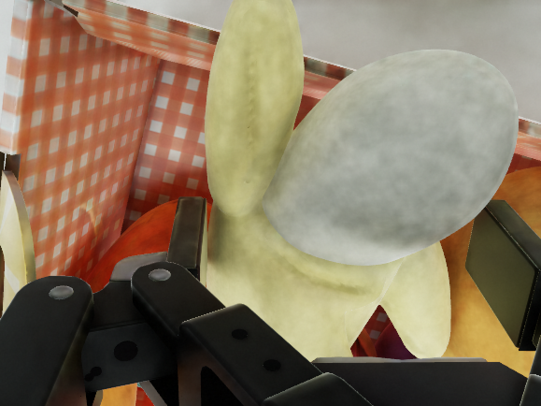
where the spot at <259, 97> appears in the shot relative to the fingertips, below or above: above
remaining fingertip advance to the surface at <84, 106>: 44 millimetres
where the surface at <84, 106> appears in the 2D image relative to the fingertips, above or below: above
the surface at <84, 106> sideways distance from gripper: 77 millimetres left
